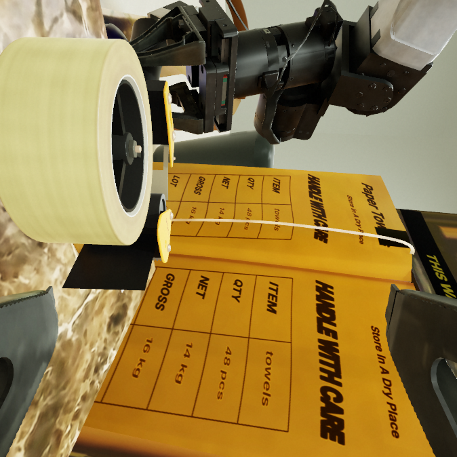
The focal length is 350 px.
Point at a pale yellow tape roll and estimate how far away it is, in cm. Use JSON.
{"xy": [60, 137], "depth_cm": 14.3}
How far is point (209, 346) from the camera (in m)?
0.798
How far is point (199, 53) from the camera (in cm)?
27.3
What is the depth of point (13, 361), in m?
0.069
